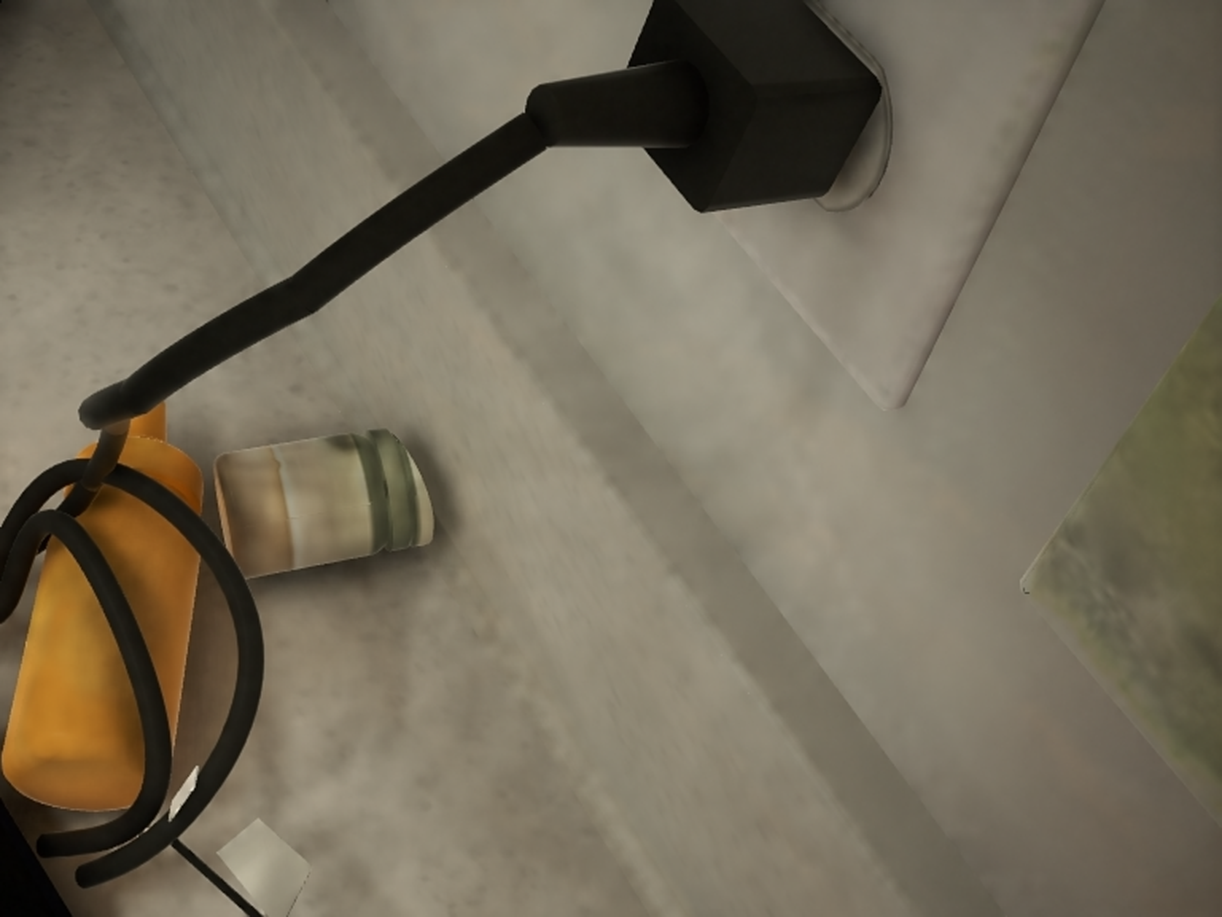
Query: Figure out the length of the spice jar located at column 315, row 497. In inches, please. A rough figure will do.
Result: 2 in.
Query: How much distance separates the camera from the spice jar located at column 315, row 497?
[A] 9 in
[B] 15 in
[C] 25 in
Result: [B]
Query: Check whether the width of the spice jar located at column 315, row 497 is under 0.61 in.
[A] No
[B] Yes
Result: [A]
